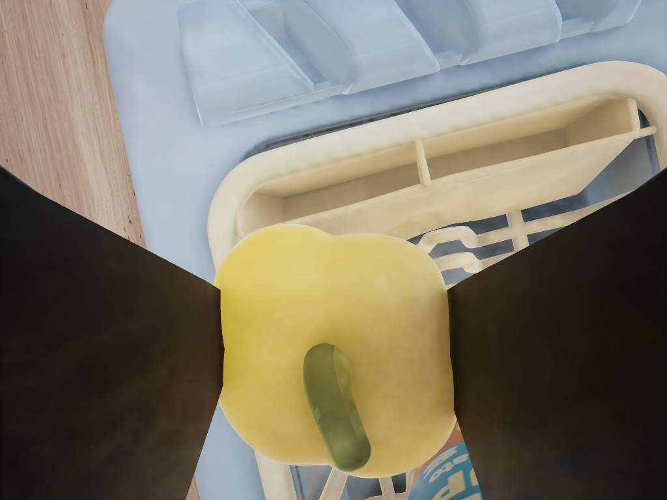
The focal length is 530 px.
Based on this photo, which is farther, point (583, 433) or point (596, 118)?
point (596, 118)

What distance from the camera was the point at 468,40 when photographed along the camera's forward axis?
13.5 centimetres

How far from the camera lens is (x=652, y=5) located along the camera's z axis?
0.138 m

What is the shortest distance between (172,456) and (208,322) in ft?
0.073

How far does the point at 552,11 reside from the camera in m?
0.125

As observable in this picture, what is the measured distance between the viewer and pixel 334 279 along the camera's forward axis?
0.091 m

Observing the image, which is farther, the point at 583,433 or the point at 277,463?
the point at 277,463

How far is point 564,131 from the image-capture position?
0.573 feet

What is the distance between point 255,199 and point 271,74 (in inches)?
1.64

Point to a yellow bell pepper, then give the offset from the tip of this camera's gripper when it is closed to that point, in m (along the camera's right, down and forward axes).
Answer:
[359,381], offset (0.005, 0.009, -0.016)

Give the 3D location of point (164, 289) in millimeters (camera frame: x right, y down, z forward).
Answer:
(-21, 5, 67)

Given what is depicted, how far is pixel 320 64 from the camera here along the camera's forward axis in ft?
0.483

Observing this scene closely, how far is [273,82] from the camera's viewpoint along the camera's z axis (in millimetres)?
141

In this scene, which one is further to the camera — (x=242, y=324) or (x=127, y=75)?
(x=127, y=75)

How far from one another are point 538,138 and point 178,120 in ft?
0.378

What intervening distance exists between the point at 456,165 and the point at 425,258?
0.095 meters

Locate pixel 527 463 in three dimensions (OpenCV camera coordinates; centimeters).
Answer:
(2.3, 2.5, 6.2)

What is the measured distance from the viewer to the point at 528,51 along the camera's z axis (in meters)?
0.143
